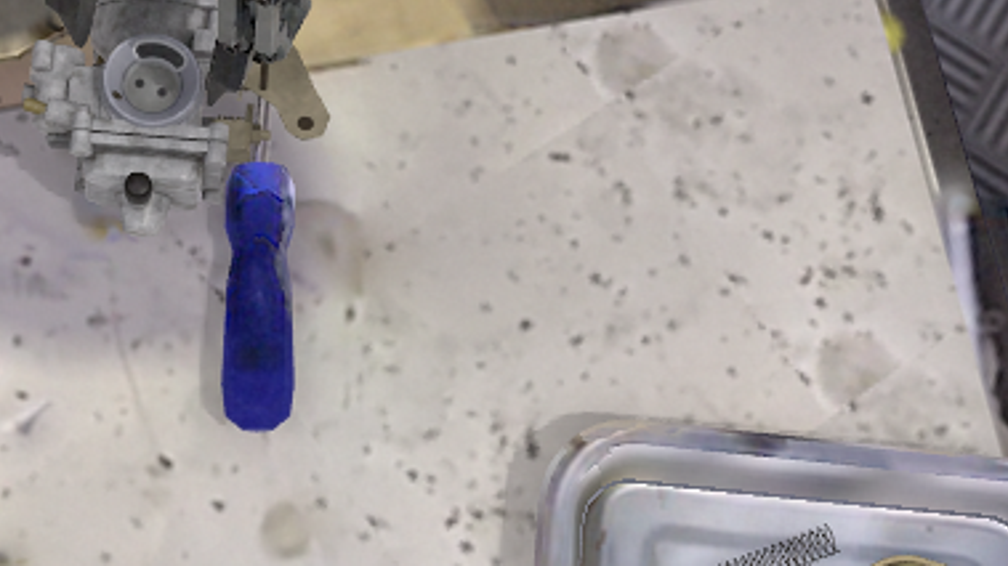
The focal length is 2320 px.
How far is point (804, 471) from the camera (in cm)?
86.5
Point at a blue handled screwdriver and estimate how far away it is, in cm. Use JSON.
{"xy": [264, 205], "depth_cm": 86.0}
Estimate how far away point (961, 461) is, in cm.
87.0
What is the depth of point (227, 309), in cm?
85.5
